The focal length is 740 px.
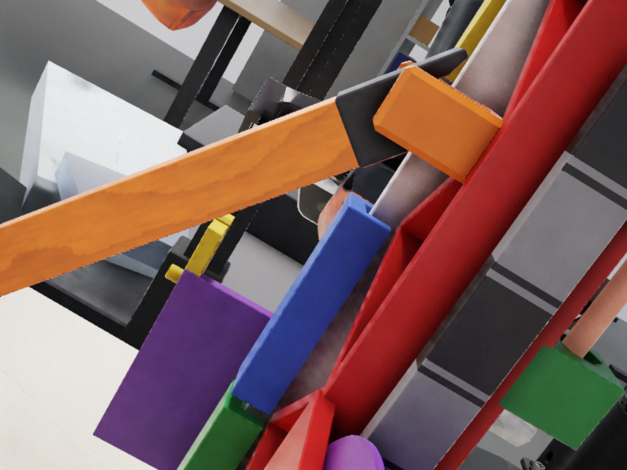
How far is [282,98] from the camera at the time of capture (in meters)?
0.29

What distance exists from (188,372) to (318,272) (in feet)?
0.31

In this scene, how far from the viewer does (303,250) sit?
3.026ft

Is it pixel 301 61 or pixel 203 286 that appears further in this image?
pixel 301 61

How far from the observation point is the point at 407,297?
0.407 ft

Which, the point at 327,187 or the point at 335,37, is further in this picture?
the point at 335,37

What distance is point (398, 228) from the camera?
0.496 ft

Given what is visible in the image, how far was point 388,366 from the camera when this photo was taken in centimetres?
12.8

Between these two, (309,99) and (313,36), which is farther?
(313,36)

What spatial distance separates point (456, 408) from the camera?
116 mm

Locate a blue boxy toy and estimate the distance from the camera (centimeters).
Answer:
[269, 383], 16.1 centimeters

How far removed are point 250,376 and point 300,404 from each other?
2.0 cm

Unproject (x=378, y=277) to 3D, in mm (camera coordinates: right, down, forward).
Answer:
(13, 8, 144)

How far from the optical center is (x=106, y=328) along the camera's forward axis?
606 millimetres

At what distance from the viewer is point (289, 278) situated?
2.859 feet

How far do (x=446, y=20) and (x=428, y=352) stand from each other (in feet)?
0.86

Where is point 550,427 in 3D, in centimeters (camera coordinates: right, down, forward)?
(4.1, 3.4, 12.9)

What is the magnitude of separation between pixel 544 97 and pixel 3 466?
268mm

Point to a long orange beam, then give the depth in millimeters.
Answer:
[288, 160], 127 millimeters
